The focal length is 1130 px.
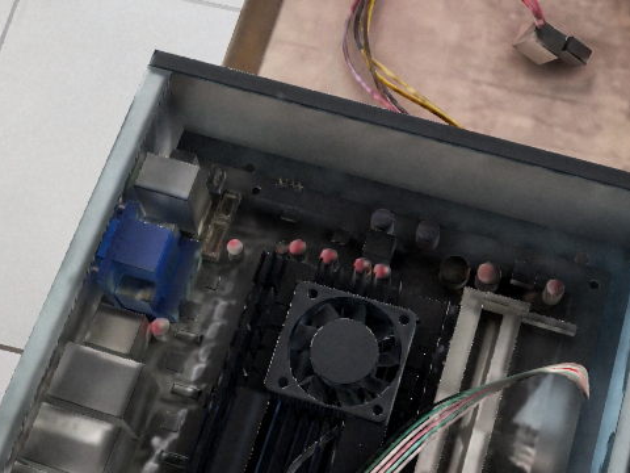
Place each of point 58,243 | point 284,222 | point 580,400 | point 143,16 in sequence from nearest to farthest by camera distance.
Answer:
point 580,400 → point 284,222 → point 58,243 → point 143,16

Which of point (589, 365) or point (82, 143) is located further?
point (82, 143)

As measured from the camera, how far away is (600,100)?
1.478 ft

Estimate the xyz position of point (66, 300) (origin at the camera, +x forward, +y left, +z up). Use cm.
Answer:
(36.2, 7.9, -2.0)

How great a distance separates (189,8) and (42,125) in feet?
0.648

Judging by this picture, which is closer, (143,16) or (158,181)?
(158,181)

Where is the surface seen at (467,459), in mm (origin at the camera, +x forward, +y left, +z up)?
(383, -52, -76)

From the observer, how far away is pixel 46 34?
119.9 centimetres

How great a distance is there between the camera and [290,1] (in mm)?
474

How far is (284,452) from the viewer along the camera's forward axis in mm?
383

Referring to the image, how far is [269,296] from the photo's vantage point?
39.8cm

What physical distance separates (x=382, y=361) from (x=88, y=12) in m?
0.916

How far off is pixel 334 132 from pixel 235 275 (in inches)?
2.54

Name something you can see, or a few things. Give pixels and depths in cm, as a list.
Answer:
- red cable (533, 37): 44.0 cm

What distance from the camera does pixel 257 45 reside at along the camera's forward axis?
46.7 cm

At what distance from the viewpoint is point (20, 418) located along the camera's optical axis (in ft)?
1.142

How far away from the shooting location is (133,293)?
395 millimetres

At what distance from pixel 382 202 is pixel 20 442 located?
0.522 feet
